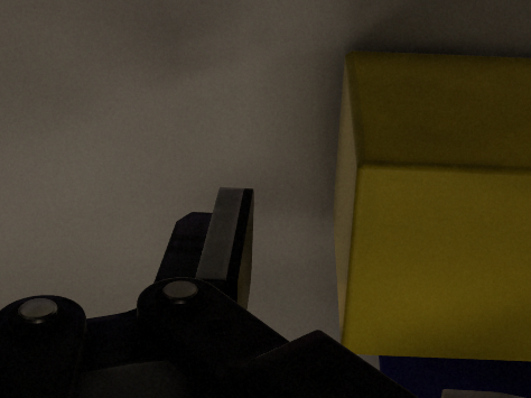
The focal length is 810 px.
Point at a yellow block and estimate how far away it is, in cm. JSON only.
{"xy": [438, 144], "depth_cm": 15.3}
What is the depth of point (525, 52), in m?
0.19
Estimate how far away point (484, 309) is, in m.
0.16
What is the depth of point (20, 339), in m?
0.10
